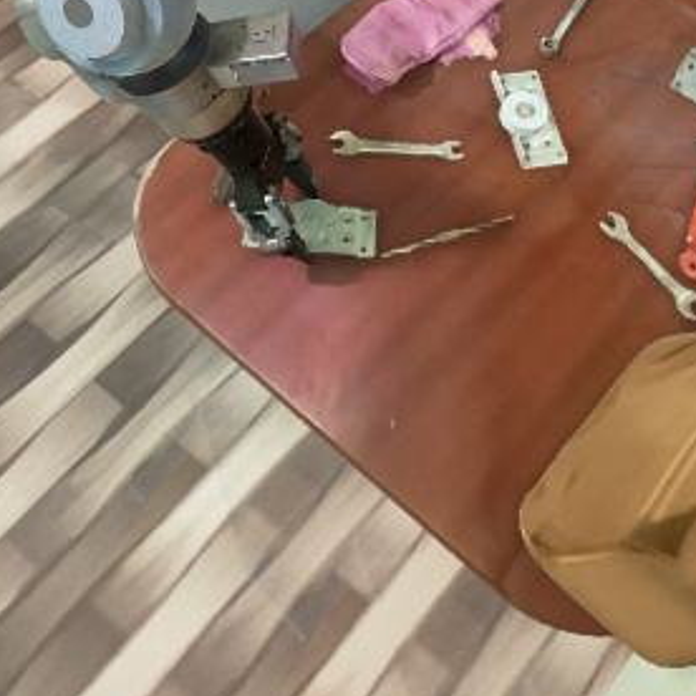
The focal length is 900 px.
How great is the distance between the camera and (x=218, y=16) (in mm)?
1171

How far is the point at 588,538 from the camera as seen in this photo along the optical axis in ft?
2.06

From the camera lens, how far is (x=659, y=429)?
25.86 inches

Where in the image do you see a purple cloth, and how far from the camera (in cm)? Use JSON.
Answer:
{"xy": [445, 23], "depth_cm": 91.3}

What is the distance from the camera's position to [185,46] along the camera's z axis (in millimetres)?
602

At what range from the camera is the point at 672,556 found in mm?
574

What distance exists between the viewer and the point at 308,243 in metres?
0.80

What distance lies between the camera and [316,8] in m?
1.18
